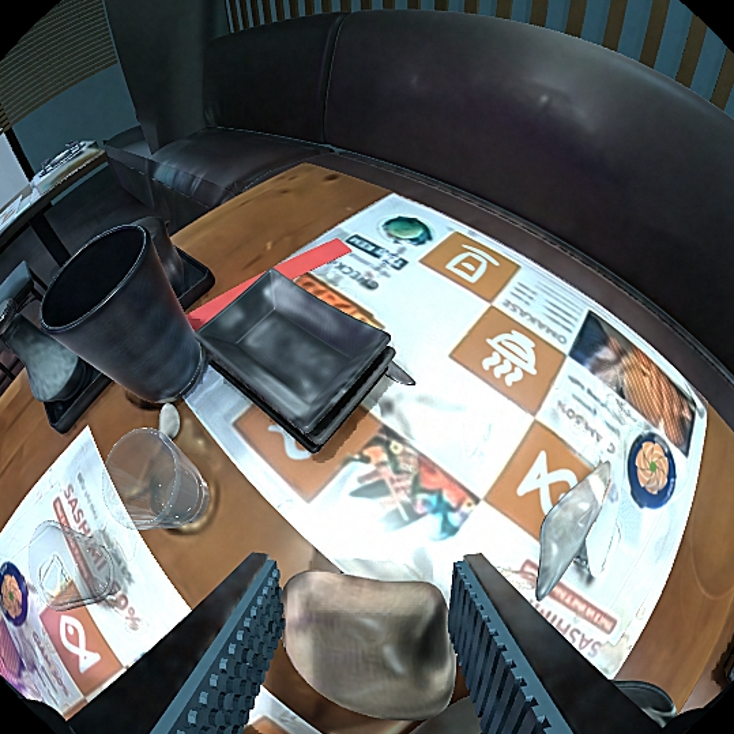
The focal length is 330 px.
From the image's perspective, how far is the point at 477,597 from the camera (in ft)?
0.17

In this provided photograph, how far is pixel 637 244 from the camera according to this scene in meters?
0.59

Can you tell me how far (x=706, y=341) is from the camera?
55.5 cm

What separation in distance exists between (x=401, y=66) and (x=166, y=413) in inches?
43.12

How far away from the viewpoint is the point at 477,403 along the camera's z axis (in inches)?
8.16

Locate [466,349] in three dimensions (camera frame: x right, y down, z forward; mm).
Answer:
(71, -13, 229)

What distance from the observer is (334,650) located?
60 millimetres

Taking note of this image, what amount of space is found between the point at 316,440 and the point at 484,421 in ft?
0.36

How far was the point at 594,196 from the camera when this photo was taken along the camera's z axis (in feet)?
2.00

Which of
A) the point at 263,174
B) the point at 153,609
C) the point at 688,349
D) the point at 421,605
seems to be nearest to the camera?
the point at 421,605

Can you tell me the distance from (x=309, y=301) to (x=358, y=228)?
15.2 cm

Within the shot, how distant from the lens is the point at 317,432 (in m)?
0.16

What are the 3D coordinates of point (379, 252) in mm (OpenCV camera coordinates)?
(11, -102, 284)

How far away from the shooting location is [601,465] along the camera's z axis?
17.8 centimetres

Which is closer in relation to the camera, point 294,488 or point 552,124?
point 294,488

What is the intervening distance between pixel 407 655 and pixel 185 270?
1.098 feet

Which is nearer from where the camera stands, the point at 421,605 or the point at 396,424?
the point at 421,605
